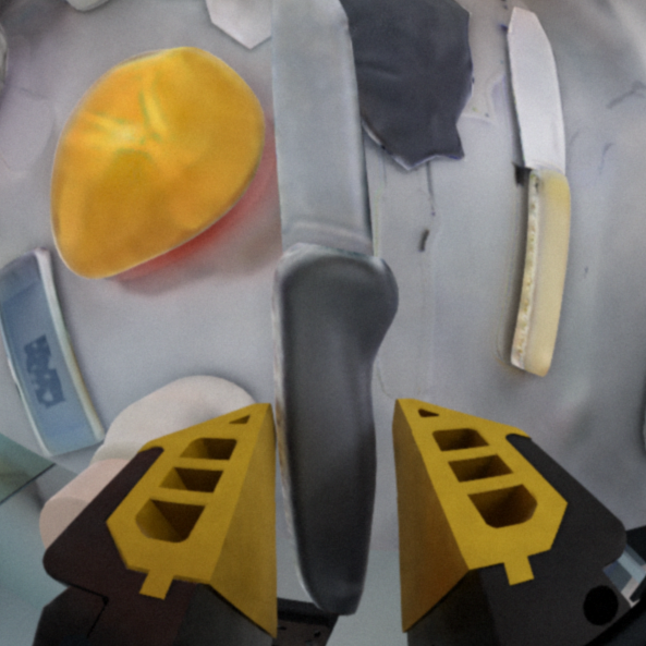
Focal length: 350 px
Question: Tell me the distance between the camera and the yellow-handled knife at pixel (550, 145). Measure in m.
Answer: 0.181 m

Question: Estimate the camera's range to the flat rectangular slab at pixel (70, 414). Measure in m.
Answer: 0.207 m

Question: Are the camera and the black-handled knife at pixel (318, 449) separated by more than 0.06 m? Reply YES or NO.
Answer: YES

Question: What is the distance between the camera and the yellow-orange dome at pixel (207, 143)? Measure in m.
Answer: 0.151 m

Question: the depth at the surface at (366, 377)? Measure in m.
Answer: 0.091 m

